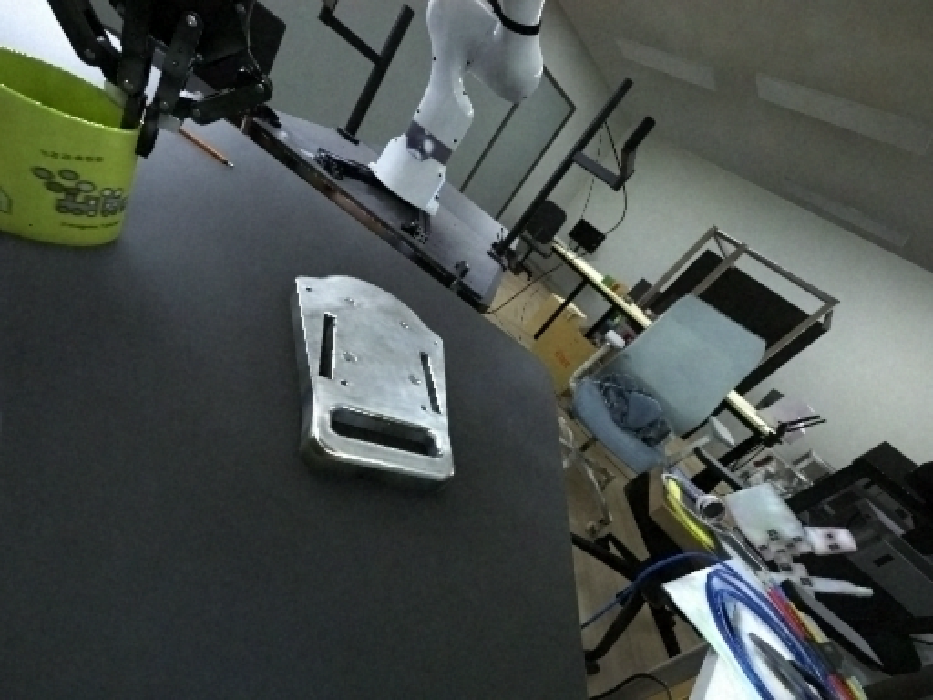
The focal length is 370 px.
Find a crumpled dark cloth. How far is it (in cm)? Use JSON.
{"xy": [629, 401], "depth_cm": 161.7}
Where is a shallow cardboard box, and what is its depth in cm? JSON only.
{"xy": [684, 516], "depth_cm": 114.9}
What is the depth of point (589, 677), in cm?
118.2
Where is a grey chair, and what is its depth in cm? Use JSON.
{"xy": [647, 360], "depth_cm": 186.7}
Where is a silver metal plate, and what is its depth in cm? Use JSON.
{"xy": [376, 329], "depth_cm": 41.2}
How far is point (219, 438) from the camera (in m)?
0.237
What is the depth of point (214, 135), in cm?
59.5
